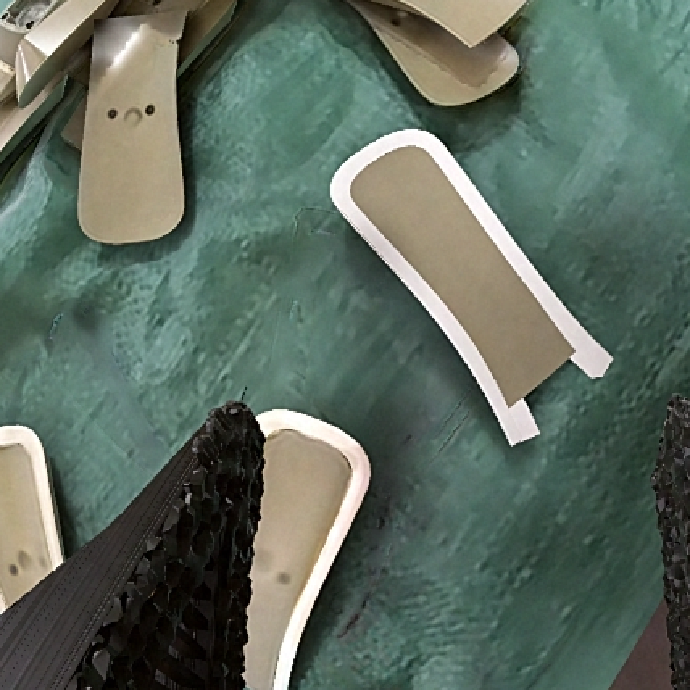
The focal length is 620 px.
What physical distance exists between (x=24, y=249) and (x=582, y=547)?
26.1 cm

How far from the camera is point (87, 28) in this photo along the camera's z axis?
0.258 metres

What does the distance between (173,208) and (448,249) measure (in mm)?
115

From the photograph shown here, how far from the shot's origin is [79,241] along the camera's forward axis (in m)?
0.262

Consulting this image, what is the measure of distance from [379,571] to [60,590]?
0.181 meters

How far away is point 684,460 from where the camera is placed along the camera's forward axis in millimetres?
86

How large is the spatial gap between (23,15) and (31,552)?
25.3cm

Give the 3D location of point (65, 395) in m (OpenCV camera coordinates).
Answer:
(-0.124, 0.024, 0.259)

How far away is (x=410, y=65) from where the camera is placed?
0.812 ft

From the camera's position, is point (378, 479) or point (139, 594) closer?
point (139, 594)

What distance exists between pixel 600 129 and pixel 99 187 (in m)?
0.217

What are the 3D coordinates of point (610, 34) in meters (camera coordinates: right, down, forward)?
(0.121, -0.145, 0.247)

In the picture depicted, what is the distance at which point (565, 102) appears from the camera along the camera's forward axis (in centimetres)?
24.4

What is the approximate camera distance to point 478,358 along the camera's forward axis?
219 mm

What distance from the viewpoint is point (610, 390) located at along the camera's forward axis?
22.4cm

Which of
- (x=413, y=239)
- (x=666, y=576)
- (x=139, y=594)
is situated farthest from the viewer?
(x=413, y=239)

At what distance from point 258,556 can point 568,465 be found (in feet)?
0.397

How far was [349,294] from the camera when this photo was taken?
0.813 feet

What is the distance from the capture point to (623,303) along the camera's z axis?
23.0 centimetres

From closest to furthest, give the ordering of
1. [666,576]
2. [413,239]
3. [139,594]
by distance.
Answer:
[139,594] → [666,576] → [413,239]

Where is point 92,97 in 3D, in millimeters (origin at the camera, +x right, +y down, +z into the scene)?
(-115, -105, 247)

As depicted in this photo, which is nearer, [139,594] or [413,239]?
[139,594]
